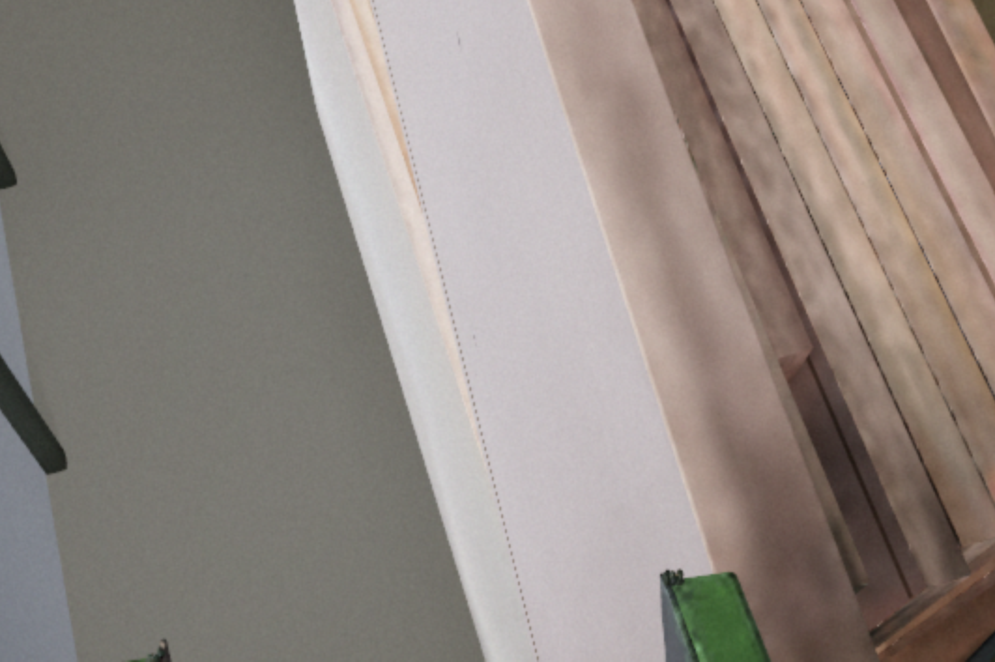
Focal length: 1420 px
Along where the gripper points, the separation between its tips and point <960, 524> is thirteen inches.
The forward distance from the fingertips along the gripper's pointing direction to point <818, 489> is thirteen inches.
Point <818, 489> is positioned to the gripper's right.
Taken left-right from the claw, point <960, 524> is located nine inches right.
